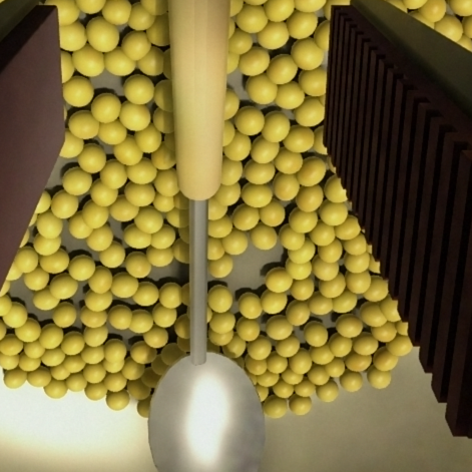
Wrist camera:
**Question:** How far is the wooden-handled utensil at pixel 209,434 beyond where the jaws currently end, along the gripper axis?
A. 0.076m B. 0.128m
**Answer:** A

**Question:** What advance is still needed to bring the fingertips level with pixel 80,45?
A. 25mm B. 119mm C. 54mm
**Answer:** C

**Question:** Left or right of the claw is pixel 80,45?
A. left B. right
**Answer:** A

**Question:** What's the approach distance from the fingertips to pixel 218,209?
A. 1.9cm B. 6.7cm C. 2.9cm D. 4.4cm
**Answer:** B

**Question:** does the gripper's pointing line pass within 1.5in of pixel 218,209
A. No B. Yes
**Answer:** A

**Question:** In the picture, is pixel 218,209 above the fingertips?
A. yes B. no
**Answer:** B

